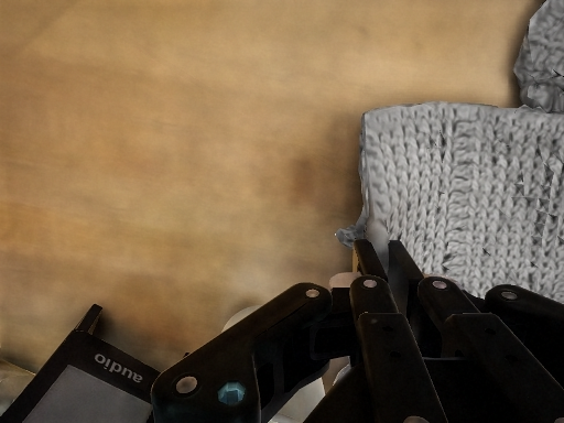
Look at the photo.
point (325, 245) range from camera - 0.209 m.
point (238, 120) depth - 0.193 m.
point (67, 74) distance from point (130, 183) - 0.059 m.
